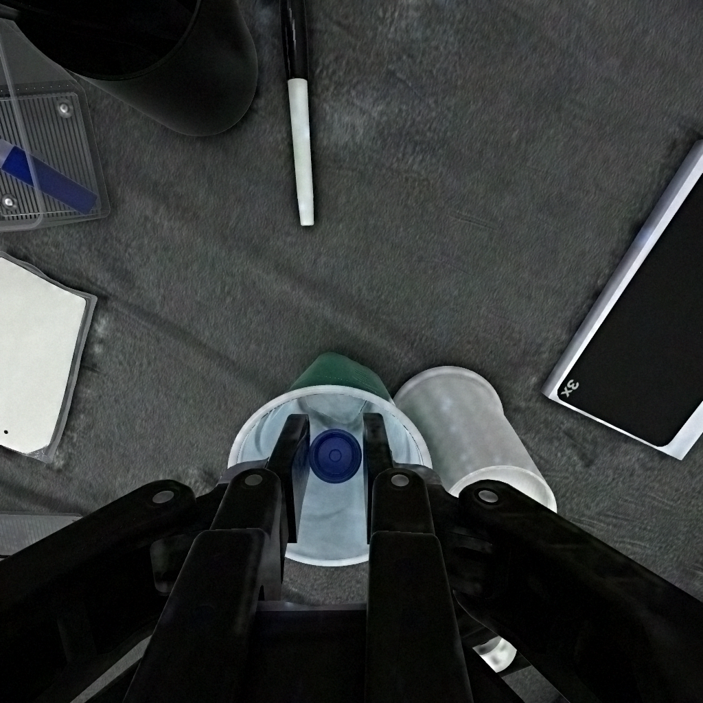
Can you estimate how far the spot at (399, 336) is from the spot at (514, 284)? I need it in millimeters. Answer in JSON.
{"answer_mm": 90}
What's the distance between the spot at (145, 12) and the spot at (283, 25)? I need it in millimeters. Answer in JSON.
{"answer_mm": 75}
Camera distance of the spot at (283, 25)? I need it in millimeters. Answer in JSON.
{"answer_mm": 233}
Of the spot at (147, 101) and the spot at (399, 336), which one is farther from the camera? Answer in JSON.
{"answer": "spot at (399, 336)"}
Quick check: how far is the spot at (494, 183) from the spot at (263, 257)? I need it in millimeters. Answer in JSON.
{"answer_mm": 166}
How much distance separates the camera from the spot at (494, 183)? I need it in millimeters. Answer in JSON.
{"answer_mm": 269}
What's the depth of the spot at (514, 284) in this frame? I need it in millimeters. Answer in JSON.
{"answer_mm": 288}
